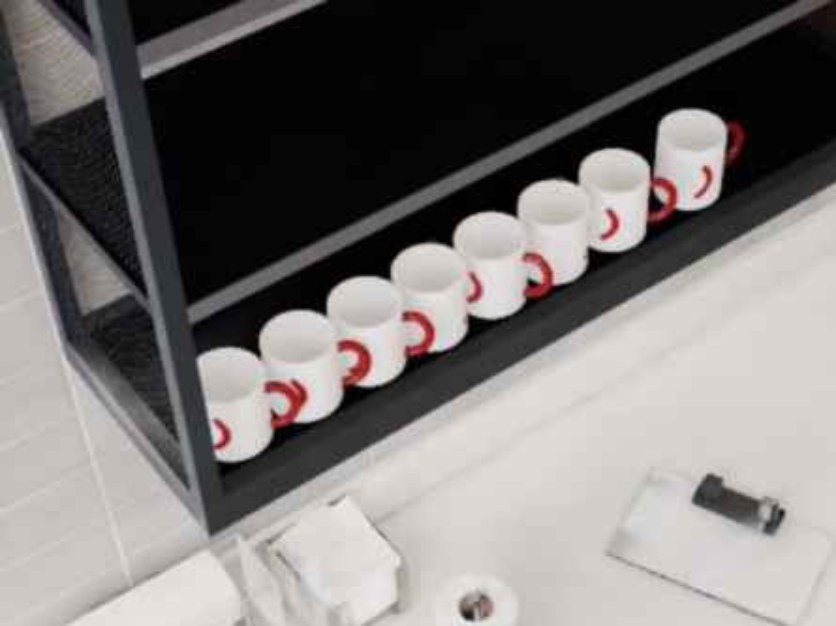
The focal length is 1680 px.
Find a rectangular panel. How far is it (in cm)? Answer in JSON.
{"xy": [754, 563], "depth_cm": 248.0}
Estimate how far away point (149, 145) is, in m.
1.407
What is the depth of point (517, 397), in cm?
259.2
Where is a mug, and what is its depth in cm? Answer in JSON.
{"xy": [307, 339], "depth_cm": 183.9}
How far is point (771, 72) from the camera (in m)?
2.239
